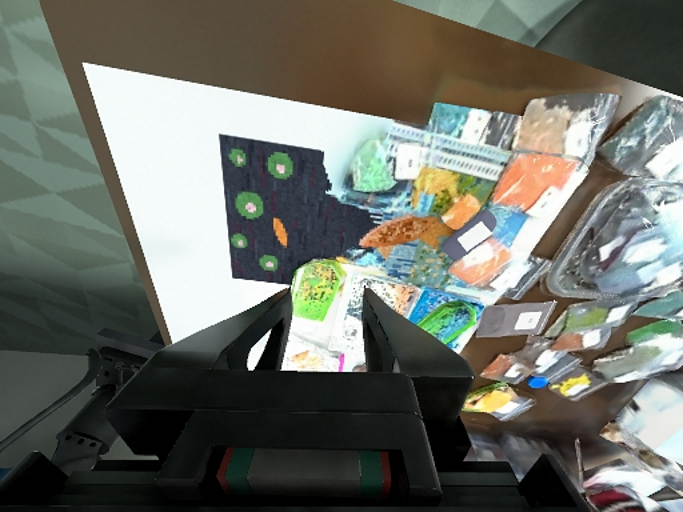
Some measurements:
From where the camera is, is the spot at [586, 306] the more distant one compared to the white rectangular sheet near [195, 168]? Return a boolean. True
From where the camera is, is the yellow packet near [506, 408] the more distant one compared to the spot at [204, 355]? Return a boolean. True
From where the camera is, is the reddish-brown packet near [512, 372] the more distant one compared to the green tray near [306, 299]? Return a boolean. True
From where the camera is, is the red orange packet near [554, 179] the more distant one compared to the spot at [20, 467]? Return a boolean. True
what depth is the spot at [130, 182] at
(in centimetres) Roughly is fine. 21
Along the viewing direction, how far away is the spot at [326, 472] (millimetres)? 39
